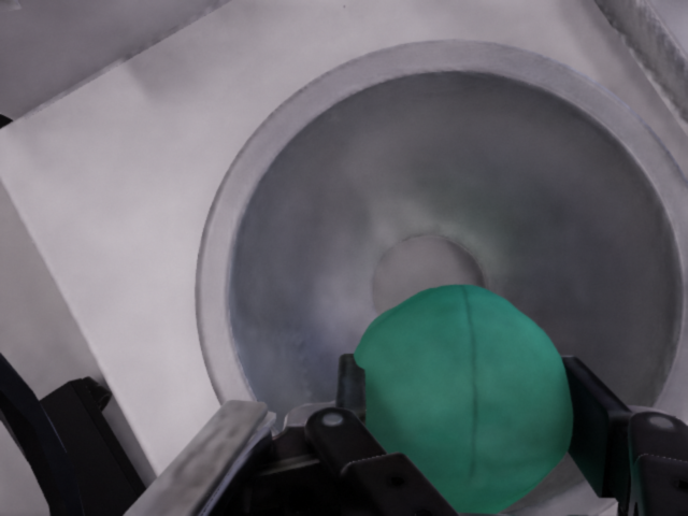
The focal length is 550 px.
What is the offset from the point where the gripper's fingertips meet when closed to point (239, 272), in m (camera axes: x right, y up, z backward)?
(-0.069, 0.031, -0.021)

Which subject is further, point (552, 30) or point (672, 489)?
point (552, 30)

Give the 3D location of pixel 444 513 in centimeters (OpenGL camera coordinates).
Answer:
(1.5, -3.8, -8.3)

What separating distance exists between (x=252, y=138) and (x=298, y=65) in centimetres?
2.9

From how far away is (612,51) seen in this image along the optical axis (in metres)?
0.183

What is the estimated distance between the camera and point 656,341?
0.183 meters

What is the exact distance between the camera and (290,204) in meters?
0.210

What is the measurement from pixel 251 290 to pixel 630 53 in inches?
5.95

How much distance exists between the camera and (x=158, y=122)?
0.186 metres

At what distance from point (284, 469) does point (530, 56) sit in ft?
0.490

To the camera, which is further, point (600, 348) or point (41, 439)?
point (600, 348)

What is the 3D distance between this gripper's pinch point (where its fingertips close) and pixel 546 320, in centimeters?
7.5

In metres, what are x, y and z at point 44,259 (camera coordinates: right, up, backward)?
(-0.099, -0.001, -0.183)

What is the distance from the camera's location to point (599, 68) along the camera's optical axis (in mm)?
182

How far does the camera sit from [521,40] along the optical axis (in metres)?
0.184

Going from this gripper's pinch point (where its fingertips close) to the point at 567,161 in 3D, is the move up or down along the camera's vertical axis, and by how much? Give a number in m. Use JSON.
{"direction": "up", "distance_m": 0.072}

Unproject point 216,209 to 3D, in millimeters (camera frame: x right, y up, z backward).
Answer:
(-42, 16, -181)

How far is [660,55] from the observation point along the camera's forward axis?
171 millimetres

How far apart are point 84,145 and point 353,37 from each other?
9.8 cm

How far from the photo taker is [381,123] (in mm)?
208

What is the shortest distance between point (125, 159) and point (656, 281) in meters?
0.183

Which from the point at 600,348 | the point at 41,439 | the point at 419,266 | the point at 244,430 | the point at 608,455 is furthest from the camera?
the point at 419,266

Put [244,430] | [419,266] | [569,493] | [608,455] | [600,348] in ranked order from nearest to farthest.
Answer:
1. [244,430]
2. [608,455]
3. [569,493]
4. [600,348]
5. [419,266]

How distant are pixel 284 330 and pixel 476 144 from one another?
4.13 inches

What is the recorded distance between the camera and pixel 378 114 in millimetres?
204

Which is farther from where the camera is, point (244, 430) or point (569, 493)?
point (569, 493)

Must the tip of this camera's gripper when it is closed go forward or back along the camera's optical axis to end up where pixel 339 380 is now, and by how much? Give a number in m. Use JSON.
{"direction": "back", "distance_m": 0.024}
